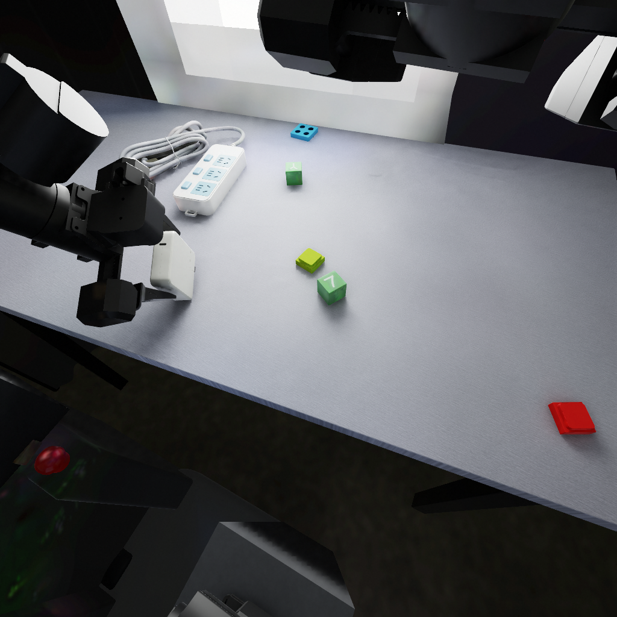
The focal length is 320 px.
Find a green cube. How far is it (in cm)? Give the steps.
Position in the image: (337, 289)
Edge pixels: (319, 294), (344, 280)
Apparent span = sqrt((344 - 319)**2 + (294 - 280)**2) = 29 px
Physical span ~ 4.1 cm
Distance = focal length * physical span / apparent span = 320 * 4.1 / 29 = 45.2 cm
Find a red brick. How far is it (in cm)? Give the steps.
Position in the image: (574, 417)
Edge pixels: (572, 402), (572, 434)
Apparent span = 434 - 402 = 32 px
Physical span ~ 3.3 cm
Distance = focal length * physical span / apparent span = 320 * 3.3 / 32 = 33.0 cm
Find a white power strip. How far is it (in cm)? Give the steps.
Position in the image: (193, 195)
Edge pixels: (195, 166), (227, 193)
Apparent span = sqrt((227 - 195)**2 + (193 - 166)**2) = 42 px
Physical span ~ 7.6 cm
Distance = focal length * physical span / apparent span = 320 * 7.6 / 42 = 57.9 cm
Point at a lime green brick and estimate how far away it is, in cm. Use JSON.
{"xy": [312, 264], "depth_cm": 46.5}
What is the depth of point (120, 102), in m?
0.80
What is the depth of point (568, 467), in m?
0.32
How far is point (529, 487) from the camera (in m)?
0.31
